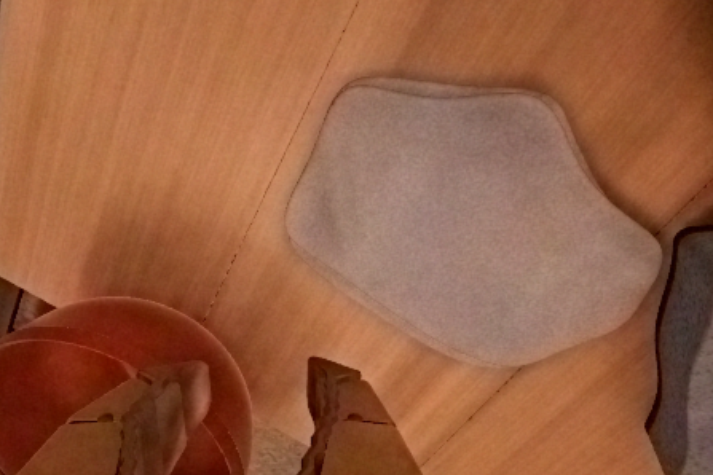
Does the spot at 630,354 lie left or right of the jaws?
The answer is right.
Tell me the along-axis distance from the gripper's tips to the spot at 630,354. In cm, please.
Around 8.0 cm to go.
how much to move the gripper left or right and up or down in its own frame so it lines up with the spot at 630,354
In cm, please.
Go 16.7 cm right and 5.5 cm down.
